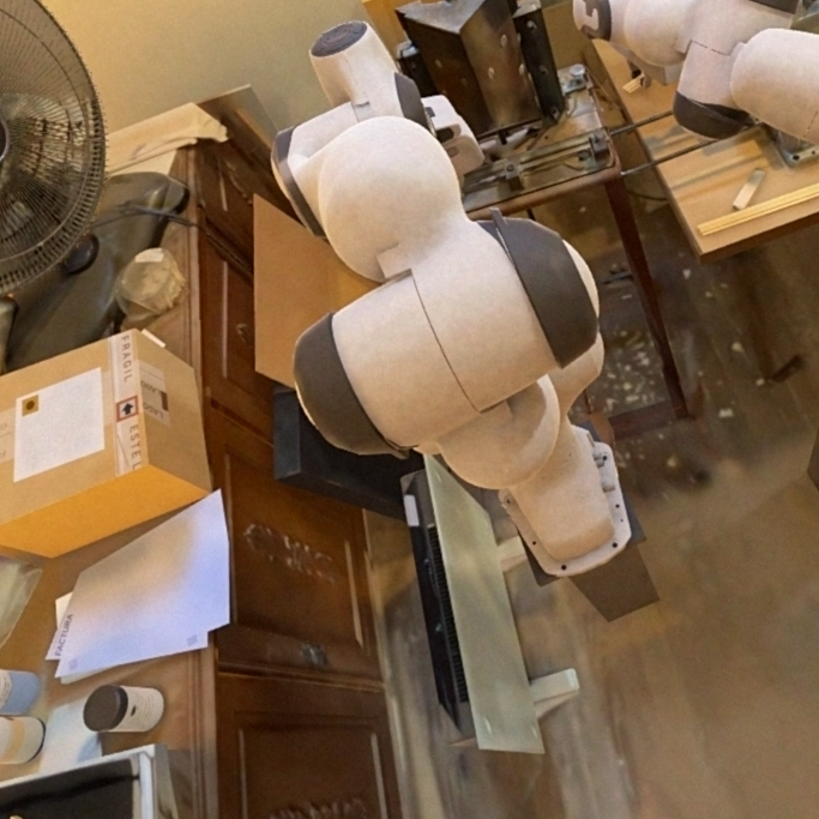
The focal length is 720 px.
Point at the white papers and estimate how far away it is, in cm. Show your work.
Pixel: (137, 589)
Opposite edges: (61, 658), (228, 558)
Size in the image = sqrt((228 - 61)^2 + (658 - 558)^2) = 195 px
True size ≈ 31.9 cm
Distance from the camera = focal length * true size / size in the image = 720 * 31.9 / 195 = 117.8 cm
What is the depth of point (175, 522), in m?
1.246
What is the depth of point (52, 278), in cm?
151.9
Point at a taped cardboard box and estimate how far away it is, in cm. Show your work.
Pixel: (72, 426)
Opposite edges: (49, 359), (112, 534)
Size in the image = sqrt((112 - 49)^2 + (534 - 359)^2) = 186 px
True size ≈ 33.0 cm
Distance from the camera = focal length * true size / size in the image = 720 * 33.0 / 186 = 127.7 cm
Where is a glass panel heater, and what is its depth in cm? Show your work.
Pixel: (468, 570)
Opposite edges: (475, 500), (518, 751)
Size in the image = sqrt((518 - 475)^2 + (751 - 500)^2) = 255 px
True size ≈ 58.2 cm
Distance from the camera = focal length * true size / size in the image = 720 * 58.2 / 255 = 164.3 cm
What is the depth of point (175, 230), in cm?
159.9
